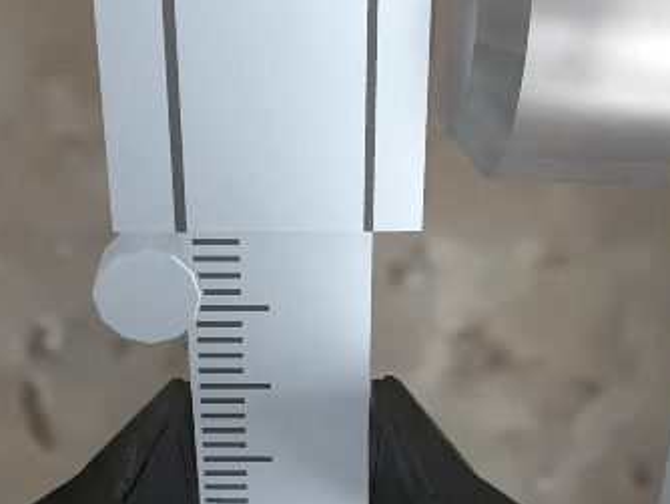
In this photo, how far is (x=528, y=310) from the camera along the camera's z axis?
163 mm

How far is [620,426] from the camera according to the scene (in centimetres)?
17.2

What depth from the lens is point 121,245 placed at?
13.2cm

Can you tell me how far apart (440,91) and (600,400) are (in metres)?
0.06

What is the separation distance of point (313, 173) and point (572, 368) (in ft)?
0.19

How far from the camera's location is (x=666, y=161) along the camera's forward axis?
120 mm

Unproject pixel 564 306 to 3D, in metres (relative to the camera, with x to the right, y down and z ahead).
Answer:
(0.030, 0.007, 0.163)

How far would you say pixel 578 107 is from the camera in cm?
11.4

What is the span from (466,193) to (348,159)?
0.03m

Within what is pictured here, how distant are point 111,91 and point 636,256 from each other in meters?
0.07

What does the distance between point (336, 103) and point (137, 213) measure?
0.077ft

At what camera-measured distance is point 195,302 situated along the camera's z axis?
133mm

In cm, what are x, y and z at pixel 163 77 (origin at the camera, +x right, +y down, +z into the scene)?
(-1.7, -1.7, 12.1)

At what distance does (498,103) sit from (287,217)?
0.03 m

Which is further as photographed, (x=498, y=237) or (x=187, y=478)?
(x=498, y=237)

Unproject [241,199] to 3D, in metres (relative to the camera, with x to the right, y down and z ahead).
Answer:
(-0.010, -0.005, 0.128)

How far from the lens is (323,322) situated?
0.14 meters

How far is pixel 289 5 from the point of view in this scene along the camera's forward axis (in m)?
0.12

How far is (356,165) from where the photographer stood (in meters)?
0.13
